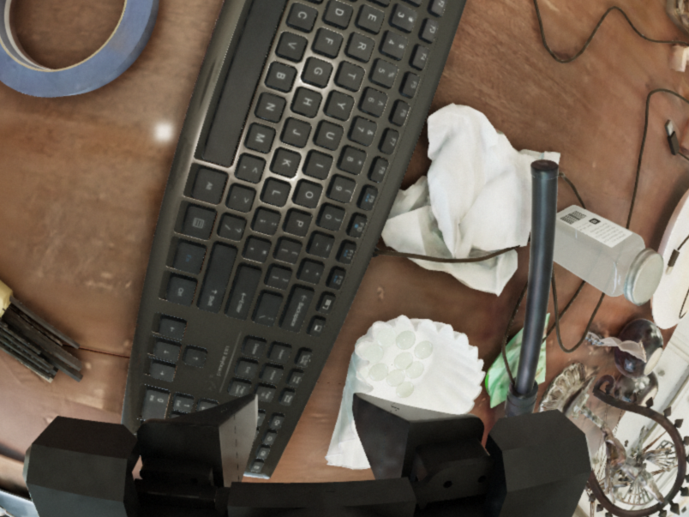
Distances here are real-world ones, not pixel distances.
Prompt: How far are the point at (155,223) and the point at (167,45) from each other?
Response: 11.2 centimeters

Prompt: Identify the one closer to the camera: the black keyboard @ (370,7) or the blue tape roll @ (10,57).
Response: The blue tape roll

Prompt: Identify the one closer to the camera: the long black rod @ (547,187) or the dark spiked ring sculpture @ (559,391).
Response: The long black rod

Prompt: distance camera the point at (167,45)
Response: 20.7 centimeters

